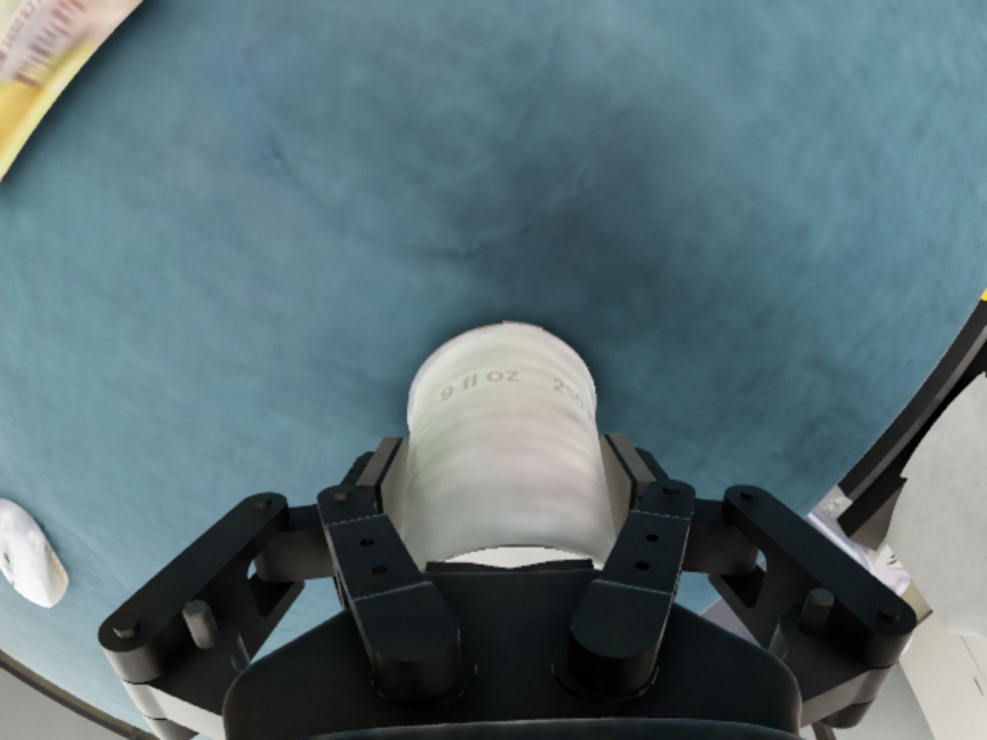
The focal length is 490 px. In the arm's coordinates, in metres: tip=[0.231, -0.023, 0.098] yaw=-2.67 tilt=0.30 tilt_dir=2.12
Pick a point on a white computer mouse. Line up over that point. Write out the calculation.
White computer mouse: at (16, 560)
Going straight down, the gripper lands at: (500, 407)
Gap right in the picture ≈ -0.330 m
Gap up in the picture ≈ -0.107 m
Picture right, in the arm's axes = (cos(yaw), sin(yaw)) = (cos(-2.67), sin(-2.67)) = (-0.891, -0.454)
Picture up, in the arm's axes = (-sin(yaw), cos(yaw)) = (0.454, -0.891)
Move = gap right × picture right + gap up × picture up = -0.330 × (-0.891, -0.454) + (-0.107) × (0.454, -0.891) = (0.245, 0.245) m
Target = tip + move = (0.231, -0.023) + (0.245, 0.245) = (0.476, 0.222) m
Length of the move = √(0.245² + 0.245²) = 0.346 m
Lined up before the move (within 0.02 m)? 0.346 ≥ 0.02, so no
